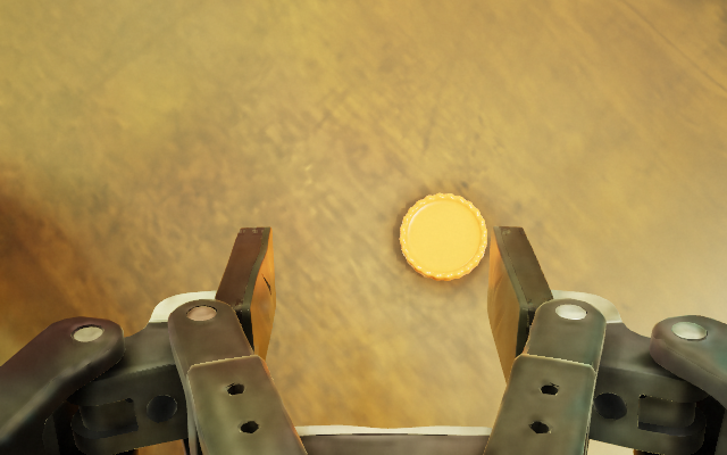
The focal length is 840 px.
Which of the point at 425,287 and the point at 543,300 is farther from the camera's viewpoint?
the point at 425,287

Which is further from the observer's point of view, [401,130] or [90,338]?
[401,130]

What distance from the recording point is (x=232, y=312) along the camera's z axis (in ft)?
0.474

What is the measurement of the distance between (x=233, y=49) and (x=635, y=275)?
17.8cm

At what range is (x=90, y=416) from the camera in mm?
140

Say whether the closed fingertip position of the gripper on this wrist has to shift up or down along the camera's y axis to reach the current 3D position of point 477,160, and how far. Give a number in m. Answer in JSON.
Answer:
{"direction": "up", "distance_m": 0.033}

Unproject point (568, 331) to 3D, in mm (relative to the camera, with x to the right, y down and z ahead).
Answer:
(34, 17, 138)

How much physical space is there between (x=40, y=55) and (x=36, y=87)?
14 mm

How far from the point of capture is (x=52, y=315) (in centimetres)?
32.3

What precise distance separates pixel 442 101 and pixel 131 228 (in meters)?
0.130

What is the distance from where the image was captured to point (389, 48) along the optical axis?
0.330 meters

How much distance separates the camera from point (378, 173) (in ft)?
1.048

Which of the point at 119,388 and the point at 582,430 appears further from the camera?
the point at 119,388

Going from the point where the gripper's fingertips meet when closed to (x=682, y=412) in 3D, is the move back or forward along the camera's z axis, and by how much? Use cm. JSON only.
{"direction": "back", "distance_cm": 5.2}

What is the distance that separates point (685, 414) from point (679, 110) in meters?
0.197

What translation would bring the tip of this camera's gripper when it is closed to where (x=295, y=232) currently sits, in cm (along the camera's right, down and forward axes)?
(-3.0, -0.6, 12.6)

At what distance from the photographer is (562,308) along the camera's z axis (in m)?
0.145

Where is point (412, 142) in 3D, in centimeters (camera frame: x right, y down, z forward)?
(1.9, -3.2, 32.1)

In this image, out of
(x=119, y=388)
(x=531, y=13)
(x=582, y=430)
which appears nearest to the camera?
(x=582, y=430)

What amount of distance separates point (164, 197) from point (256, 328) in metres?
0.180

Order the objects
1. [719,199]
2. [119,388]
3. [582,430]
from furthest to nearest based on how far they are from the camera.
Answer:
[719,199], [119,388], [582,430]

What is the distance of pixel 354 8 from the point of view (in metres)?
0.335

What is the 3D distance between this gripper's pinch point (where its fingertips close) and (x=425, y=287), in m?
0.118

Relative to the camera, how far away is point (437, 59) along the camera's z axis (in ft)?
1.071

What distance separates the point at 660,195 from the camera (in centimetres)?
30.5

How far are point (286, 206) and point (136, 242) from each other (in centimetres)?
6.0

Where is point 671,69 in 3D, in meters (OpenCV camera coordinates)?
(0.116, -0.059, 0.315)
